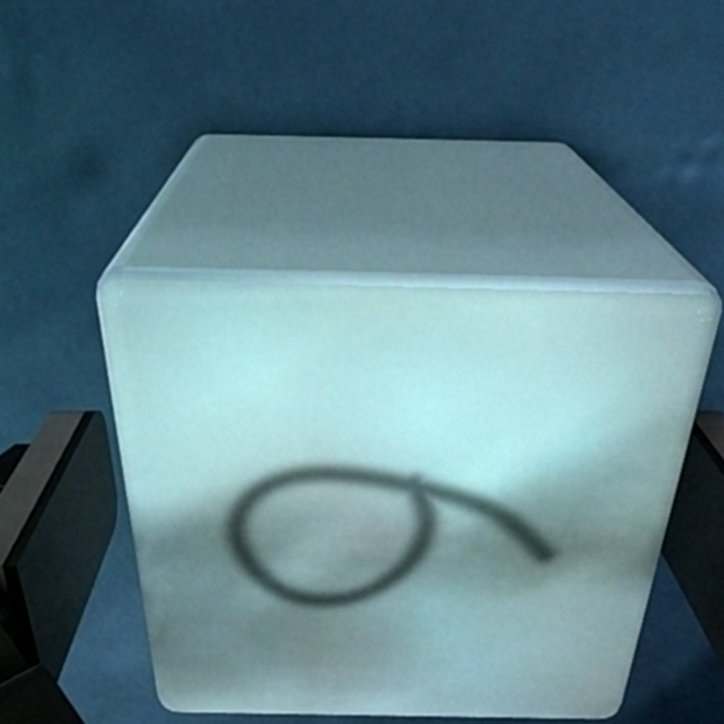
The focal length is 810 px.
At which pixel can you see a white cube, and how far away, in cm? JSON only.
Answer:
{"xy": [468, 389], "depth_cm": 9.4}

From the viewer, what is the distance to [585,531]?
10.4 centimetres

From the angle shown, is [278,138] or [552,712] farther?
[278,138]

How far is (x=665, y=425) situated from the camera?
0.317 feet

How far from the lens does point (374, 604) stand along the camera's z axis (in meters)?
0.109

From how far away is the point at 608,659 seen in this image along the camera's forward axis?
0.377ft

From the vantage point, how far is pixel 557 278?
9.0 centimetres

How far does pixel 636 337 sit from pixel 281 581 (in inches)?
2.14

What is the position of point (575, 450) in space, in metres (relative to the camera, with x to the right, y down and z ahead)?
(0.026, 0.011, 0.098)

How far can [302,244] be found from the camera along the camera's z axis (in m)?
0.097

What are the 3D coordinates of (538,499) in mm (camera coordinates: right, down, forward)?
(22, 17, 101)

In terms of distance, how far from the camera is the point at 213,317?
89 millimetres

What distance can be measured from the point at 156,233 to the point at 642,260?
0.190 feet

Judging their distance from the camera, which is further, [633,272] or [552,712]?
[552,712]

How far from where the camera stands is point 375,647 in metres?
0.113

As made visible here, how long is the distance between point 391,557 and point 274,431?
24mm

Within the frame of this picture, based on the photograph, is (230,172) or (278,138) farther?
(278,138)

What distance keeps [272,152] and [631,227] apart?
6.0 centimetres
